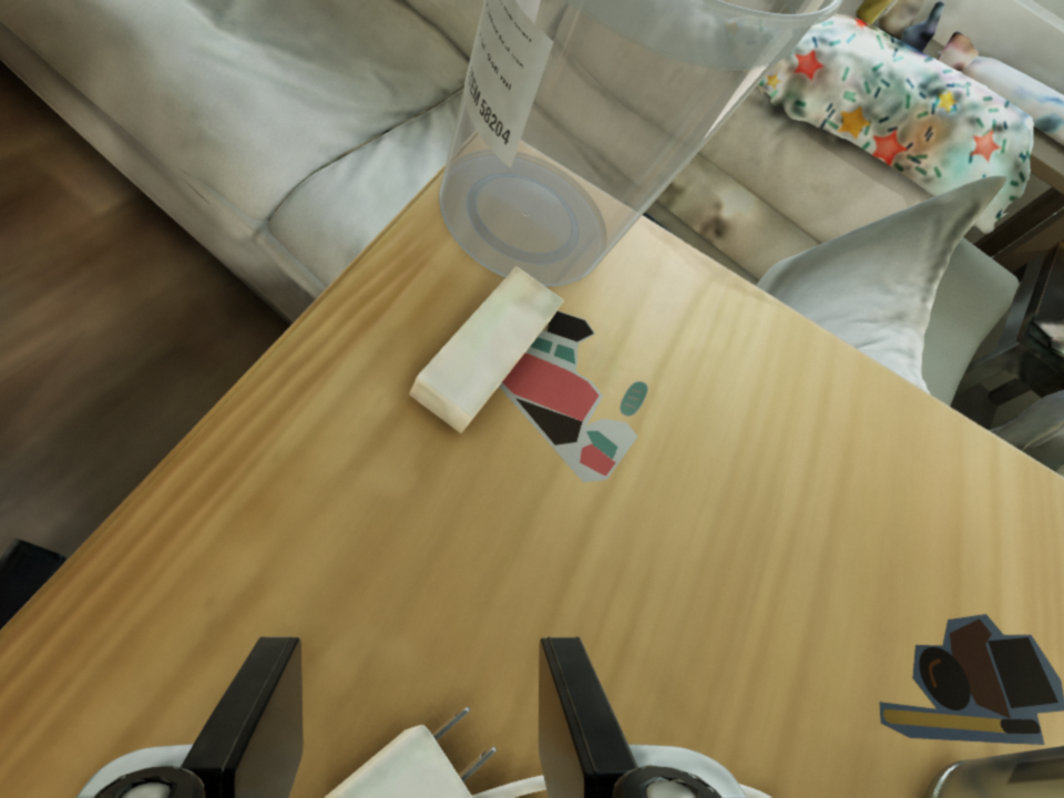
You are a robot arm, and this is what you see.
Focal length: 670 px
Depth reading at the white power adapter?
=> 17.5 centimeters
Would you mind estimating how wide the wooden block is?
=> 2.6 centimeters
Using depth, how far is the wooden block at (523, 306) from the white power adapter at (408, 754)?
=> 17.1 centimeters
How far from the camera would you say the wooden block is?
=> 27.8 centimeters
